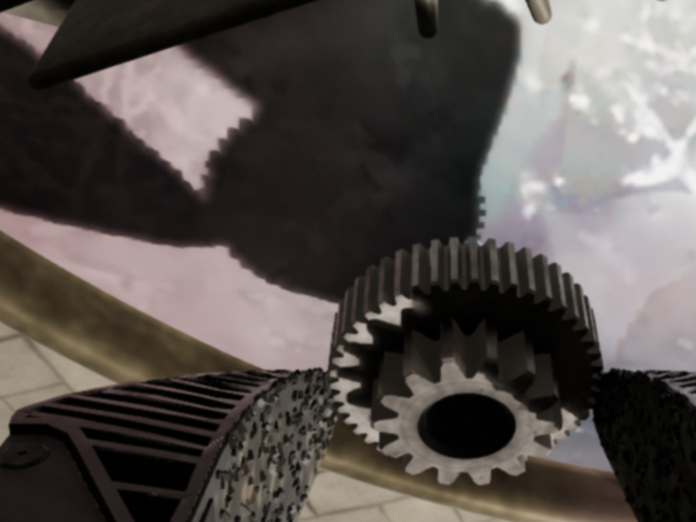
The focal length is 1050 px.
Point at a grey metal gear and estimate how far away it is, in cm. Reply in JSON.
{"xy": [507, 366], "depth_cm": 14.6}
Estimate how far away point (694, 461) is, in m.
0.12
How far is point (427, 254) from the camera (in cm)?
15.2
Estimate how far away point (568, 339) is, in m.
0.15
